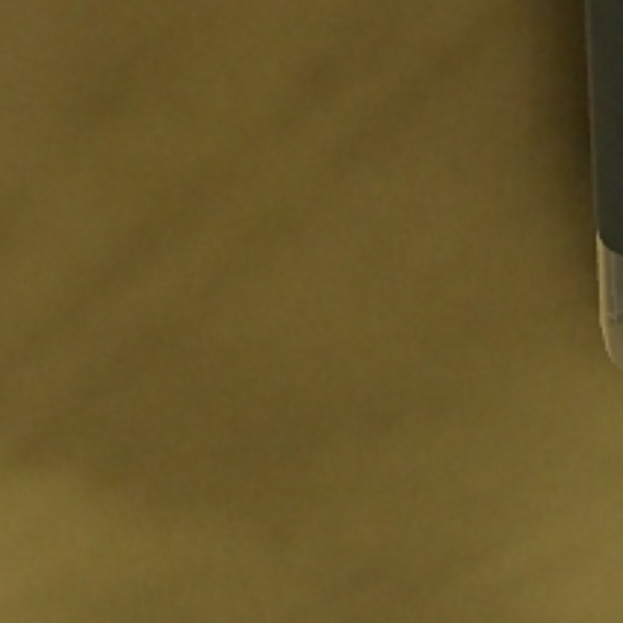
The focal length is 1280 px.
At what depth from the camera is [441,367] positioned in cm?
11.8

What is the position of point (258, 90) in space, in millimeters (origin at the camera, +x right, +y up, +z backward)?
(-4, 16, -96)

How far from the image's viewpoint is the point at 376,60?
3.71 inches

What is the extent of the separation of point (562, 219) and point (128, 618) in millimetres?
74

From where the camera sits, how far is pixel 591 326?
0.376ft

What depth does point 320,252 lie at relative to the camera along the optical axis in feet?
0.35

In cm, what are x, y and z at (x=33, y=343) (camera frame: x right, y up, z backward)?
(-2.5, -0.3, -11.4)

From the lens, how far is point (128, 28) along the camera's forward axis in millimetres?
91

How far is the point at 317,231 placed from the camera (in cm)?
10.6

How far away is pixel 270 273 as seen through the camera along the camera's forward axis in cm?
10.9

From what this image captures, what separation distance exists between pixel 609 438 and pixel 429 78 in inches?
1.82

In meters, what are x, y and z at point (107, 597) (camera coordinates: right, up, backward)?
(-0.024, -0.033, -0.146)

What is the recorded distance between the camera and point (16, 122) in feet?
0.32

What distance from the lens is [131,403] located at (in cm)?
12.1
